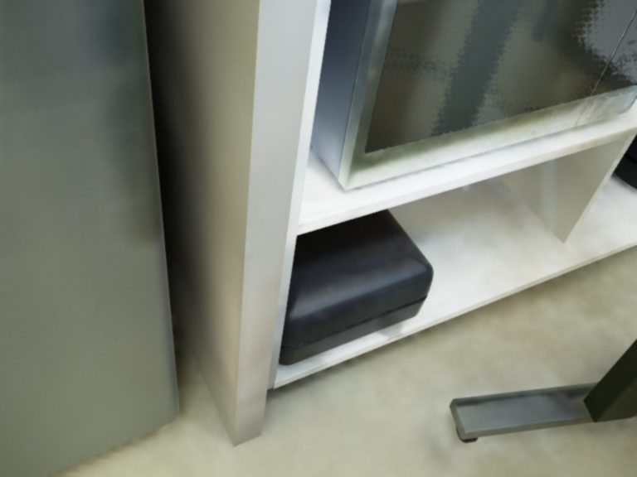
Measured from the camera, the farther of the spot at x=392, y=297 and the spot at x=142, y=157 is the spot at x=392, y=297.
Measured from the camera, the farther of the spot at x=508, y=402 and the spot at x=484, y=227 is the spot at x=484, y=227.
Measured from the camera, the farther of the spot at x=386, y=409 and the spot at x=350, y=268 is the spot at x=386, y=409.
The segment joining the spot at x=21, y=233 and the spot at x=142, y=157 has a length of 13 cm.
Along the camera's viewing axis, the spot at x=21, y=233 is 60 cm out.
